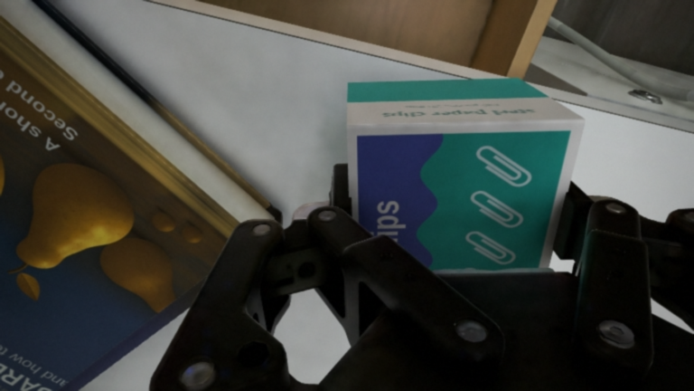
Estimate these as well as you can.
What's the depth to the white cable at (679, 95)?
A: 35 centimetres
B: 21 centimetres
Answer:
A
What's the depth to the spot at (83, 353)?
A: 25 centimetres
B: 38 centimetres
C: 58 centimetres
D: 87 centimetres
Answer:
A
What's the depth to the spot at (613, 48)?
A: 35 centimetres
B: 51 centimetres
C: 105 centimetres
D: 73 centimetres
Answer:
C
